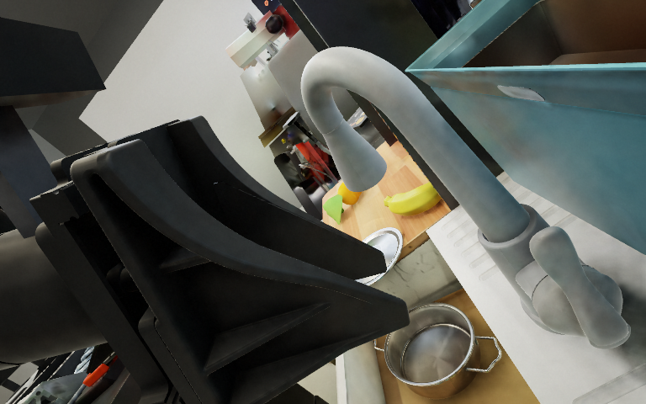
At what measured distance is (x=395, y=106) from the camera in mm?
150

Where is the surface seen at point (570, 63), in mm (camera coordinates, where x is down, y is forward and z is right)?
(-86, 197, 155)

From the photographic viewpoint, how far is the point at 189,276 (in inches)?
4.30

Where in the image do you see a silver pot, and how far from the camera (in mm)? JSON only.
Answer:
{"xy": [442, 357], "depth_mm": 340}

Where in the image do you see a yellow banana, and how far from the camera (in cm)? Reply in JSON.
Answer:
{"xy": [418, 204], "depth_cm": 38.8}

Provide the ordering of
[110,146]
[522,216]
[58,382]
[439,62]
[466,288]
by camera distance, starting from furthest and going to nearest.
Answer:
[58,382] > [466,288] > [439,62] > [522,216] > [110,146]

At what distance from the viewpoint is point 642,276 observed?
0.185 m

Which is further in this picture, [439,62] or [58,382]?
[58,382]

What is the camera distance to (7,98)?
10.4 cm

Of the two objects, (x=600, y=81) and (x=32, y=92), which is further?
(x=32, y=92)

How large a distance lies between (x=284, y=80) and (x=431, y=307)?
1.714 metres

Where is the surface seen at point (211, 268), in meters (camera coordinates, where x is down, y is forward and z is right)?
(0.023, 0.109, -0.039)

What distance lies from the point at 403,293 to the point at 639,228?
0.295 m

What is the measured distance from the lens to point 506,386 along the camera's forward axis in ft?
0.928

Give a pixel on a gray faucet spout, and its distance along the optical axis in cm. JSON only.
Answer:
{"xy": [439, 142], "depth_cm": 15.6}

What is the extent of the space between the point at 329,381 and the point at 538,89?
126.0 centimetres

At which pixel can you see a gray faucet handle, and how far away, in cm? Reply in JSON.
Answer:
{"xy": [583, 293], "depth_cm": 13.3}

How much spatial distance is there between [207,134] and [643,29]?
216 mm

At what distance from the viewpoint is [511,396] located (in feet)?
0.898

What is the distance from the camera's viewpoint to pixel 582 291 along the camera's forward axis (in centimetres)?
13.3

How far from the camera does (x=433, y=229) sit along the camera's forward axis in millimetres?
361
